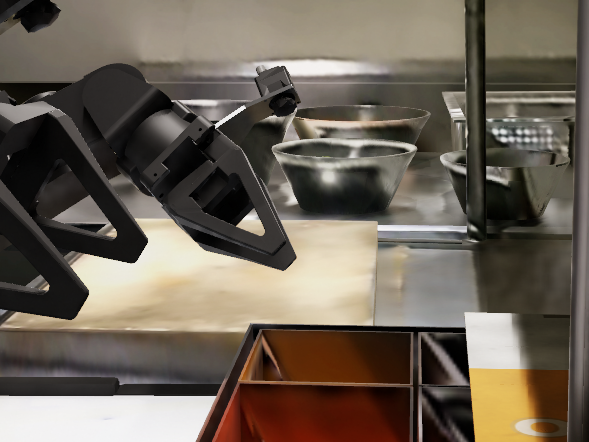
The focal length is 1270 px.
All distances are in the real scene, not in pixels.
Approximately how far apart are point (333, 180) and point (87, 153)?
41.50 inches

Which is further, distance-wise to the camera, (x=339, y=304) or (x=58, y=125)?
(x=339, y=304)

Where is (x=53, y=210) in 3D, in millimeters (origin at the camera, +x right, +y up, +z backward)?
(-186, 8, -982)

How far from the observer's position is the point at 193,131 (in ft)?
2.94

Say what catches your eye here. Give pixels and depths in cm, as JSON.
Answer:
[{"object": "black knife", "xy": [43, 388], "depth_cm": 97.0}, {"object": "steel bowl", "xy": [360, 175], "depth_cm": 166.2}]

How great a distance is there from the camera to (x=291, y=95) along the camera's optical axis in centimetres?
94.5

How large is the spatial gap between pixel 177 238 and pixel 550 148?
26.14 inches

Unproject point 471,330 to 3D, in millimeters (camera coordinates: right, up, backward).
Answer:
(107, -66, -766)

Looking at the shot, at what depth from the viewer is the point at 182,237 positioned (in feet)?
4.43

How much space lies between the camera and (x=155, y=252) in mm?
1279

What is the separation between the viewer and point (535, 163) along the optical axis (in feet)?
5.72

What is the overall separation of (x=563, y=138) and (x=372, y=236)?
21.20 inches

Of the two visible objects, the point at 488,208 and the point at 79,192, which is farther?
the point at 488,208

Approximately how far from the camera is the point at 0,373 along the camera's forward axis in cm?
100.6

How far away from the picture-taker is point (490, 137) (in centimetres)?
177.2

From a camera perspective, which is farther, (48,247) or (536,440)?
(536,440)

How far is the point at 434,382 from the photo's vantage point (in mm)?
782

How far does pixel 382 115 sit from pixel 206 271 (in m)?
1.05
